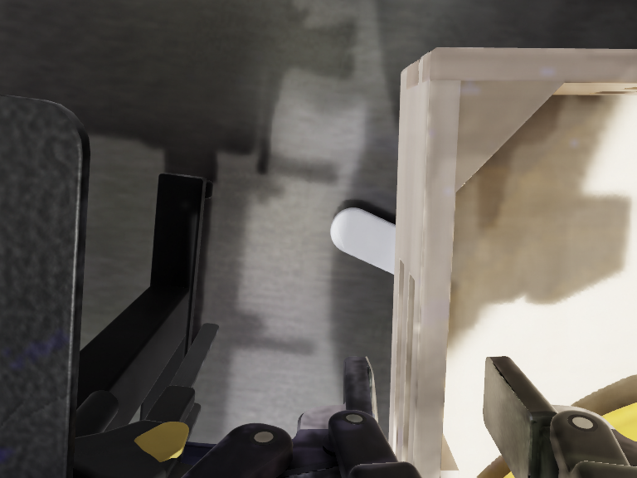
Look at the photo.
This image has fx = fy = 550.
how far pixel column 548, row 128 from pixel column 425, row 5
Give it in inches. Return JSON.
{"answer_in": 30.8}
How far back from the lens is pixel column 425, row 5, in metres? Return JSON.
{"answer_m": 0.895}
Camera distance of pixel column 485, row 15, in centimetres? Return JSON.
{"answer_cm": 89.9}
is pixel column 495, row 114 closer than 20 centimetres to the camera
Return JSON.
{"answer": true}
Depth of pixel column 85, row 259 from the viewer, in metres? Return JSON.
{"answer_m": 0.973}
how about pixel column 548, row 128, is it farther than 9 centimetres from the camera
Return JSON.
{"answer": true}
